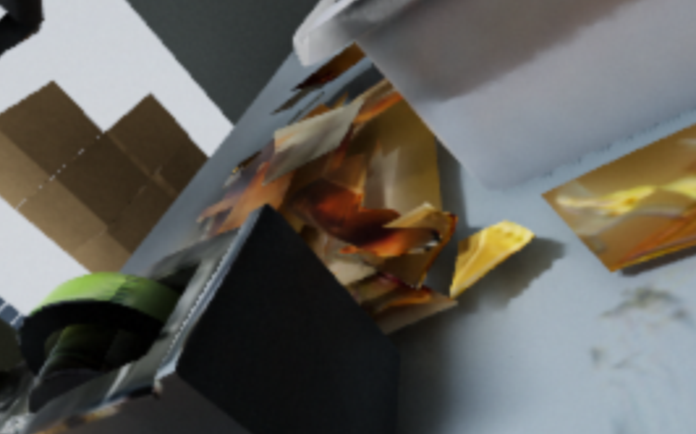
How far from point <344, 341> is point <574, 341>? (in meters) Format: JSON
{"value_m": 0.056}
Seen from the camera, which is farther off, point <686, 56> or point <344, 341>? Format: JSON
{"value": "point <686, 56>"}
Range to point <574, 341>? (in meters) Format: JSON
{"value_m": 0.124}
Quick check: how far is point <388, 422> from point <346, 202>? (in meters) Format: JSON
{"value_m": 0.101}
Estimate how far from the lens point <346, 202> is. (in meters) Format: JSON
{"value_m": 0.214}
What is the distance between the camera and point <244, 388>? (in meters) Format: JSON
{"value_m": 0.092}
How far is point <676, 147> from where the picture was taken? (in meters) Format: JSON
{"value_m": 0.148}
